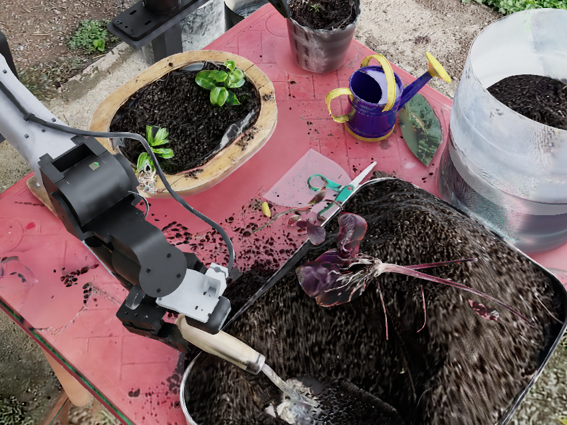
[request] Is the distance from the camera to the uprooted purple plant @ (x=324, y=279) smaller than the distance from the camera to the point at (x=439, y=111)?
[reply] Yes.
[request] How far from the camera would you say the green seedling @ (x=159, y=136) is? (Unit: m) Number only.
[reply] 1.19
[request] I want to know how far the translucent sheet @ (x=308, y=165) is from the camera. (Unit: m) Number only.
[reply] 1.32
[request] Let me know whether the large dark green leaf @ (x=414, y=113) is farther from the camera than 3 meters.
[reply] No.
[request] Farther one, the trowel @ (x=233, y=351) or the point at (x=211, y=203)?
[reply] point at (x=211, y=203)
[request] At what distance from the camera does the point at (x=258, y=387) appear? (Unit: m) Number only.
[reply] 1.03
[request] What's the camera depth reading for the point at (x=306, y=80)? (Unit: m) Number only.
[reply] 1.43
